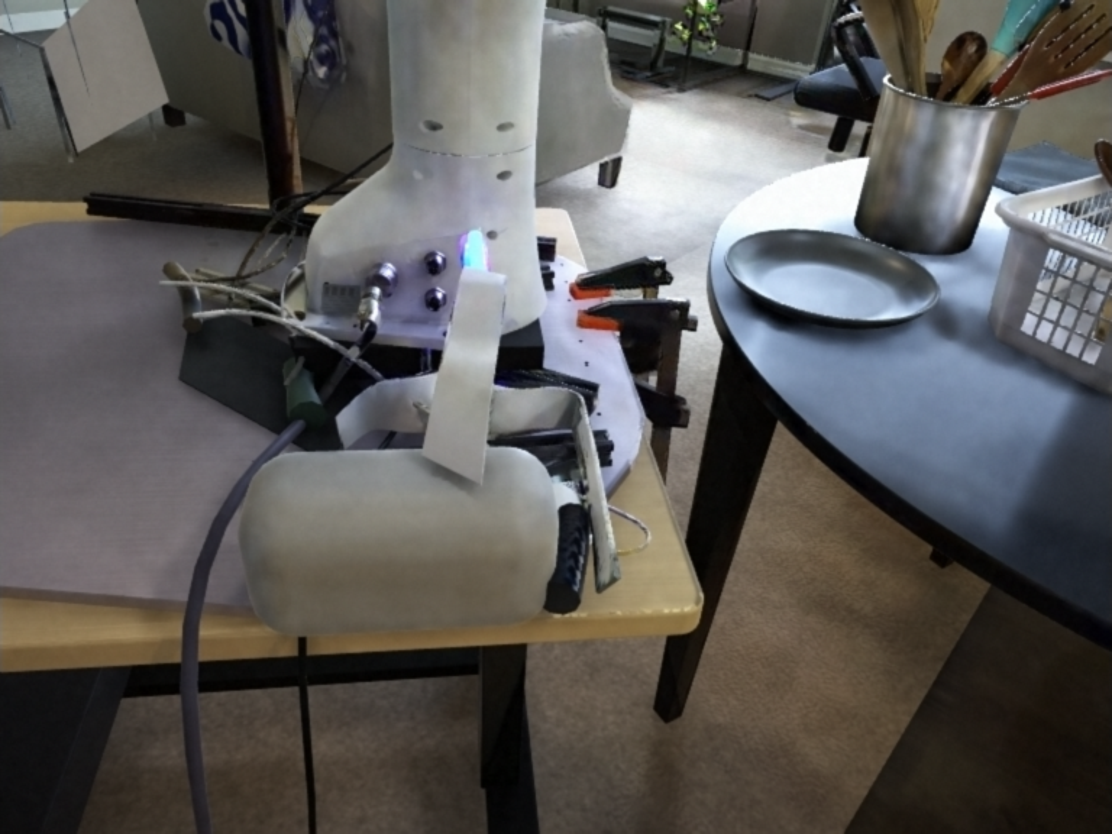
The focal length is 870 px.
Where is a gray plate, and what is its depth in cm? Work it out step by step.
Pixel: (807, 277)
Edge pixels: (724, 258), (938, 301)
Apparent span = √((938 - 724)² + (301 - 258)²) = 218 px
Physical span ≈ 20.0 cm
Depth = focal length × physical span / apparent span = 870 × 20.0 / 218 = 79.8 cm
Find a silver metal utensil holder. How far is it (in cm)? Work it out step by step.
Pixel: (908, 197)
Edge pixels: (871, 150), (996, 176)
Apparent span = √((996 - 871)² + (176 - 150)²) = 128 px
Physical span ≈ 12.7 cm
Depth = focal length × physical span / apparent span = 870 × 12.7 / 128 = 86.3 cm
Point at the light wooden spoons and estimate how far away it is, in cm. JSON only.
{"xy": [882, 13], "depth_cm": 83.6}
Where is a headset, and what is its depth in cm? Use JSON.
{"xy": [364, 513], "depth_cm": 44.1}
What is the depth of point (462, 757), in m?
1.253
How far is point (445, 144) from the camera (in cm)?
62.4
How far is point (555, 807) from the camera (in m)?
1.200
